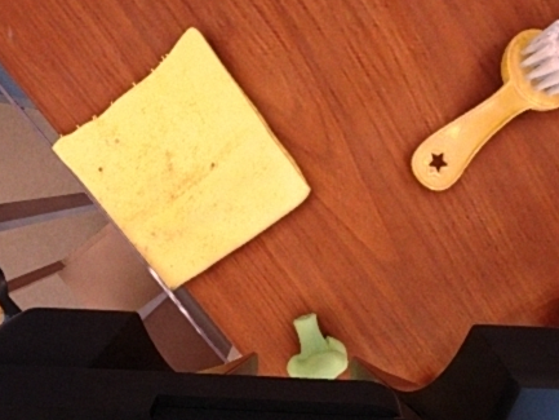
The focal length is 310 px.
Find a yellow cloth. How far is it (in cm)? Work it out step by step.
Position in the image: (208, 202)
Edge pixels: (127, 91), (250, 240)
Apparent span = √((250 − 127)² + (240 − 91)²) = 193 px
Real span ≈ 10.2 cm
Distance = focal length × real span / apparent span = 310 × 10.2 / 193 = 16.4 cm
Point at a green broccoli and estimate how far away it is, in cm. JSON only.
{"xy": [316, 359], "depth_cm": 16.8}
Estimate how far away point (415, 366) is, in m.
0.197
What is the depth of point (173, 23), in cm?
16.6
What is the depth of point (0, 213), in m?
0.352
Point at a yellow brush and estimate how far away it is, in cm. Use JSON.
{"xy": [536, 79], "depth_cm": 15.0}
